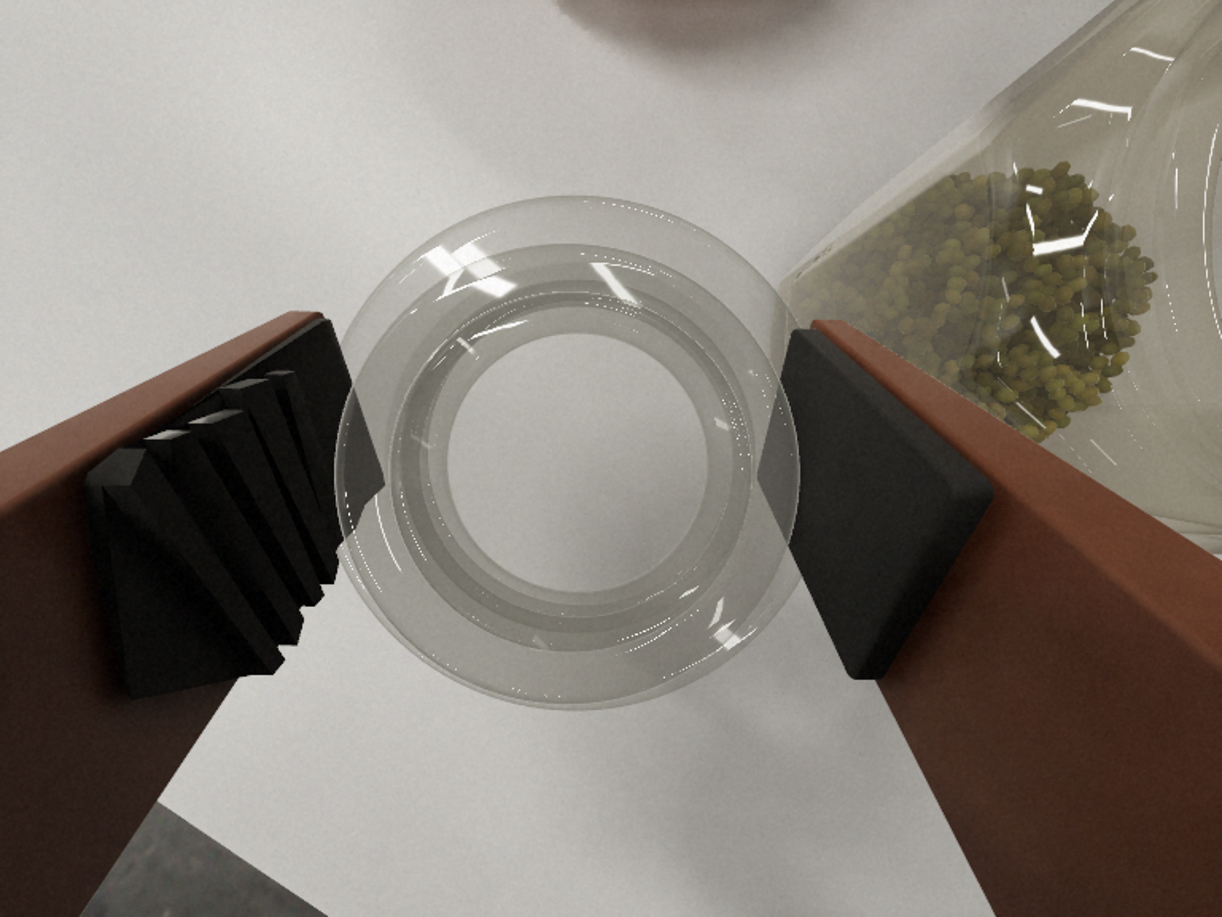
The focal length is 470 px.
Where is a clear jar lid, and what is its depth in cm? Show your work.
Location: (519, 524)
Opposite edges: (335, 454), (798, 451)
Size in pixels = sqrt((798 - 335)^2 + (454 - 451)^2) = 463 px
Physical size ≈ 5.6 cm
Distance from the camera = focal length * physical size / size in pixels = 470 * 5.6 / 463 = 5.7 cm
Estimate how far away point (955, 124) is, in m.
0.205
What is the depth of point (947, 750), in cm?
3.9
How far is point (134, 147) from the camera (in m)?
0.191
